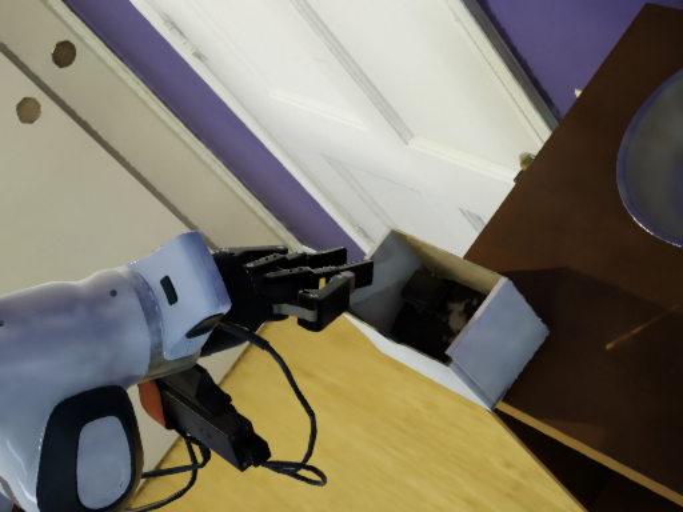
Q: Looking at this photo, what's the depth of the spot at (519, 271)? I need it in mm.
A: 1160 mm or so.
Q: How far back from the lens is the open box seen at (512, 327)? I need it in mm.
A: It's 1072 mm away.
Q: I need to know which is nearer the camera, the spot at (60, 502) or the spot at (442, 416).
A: The spot at (60, 502), by the look of it.
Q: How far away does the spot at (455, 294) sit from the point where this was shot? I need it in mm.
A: About 1151 mm from the camera.
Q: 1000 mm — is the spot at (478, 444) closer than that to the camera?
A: no
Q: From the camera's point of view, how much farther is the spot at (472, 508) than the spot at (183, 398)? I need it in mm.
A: 1826 mm, approximately.
